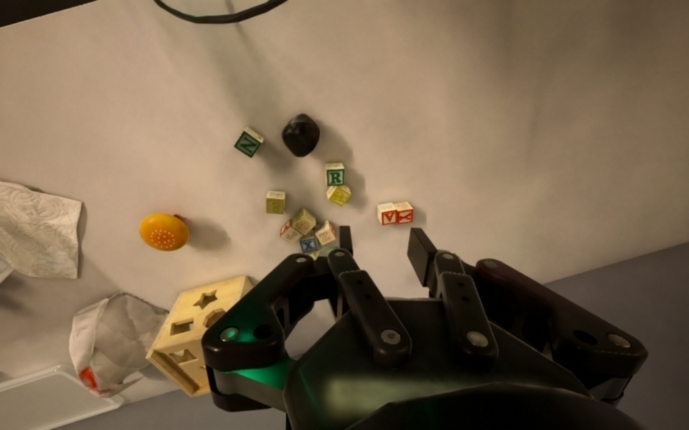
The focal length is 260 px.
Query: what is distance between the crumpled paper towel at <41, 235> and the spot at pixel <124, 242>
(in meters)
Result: I'd say 0.115 meters.
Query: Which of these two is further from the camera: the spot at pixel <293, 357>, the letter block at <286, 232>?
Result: The spot at pixel <293, 357> is the farther one.
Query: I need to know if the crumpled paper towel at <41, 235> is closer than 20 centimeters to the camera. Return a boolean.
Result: false
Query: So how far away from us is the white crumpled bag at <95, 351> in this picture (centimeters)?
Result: The depth is 56.2 centimeters.
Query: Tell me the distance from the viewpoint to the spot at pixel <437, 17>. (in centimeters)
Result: It's 36.1 centimeters away.
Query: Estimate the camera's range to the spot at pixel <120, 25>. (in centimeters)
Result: It's roughly 31.7 centimeters from the lens.
